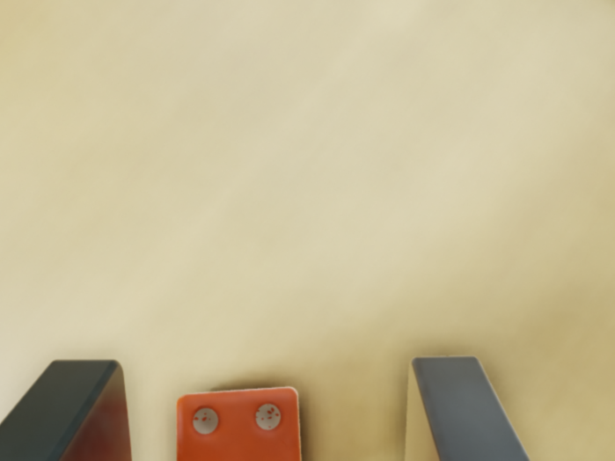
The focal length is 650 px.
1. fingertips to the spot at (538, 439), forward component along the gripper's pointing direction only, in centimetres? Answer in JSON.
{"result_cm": 1.5}
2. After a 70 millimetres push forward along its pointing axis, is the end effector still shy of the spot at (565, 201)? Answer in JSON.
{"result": false}
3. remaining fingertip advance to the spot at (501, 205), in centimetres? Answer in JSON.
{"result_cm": 3.2}
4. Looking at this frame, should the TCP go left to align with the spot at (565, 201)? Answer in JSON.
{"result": false}
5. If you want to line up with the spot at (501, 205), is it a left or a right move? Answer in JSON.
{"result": "right"}
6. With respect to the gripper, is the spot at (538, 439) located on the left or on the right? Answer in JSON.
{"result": "right"}
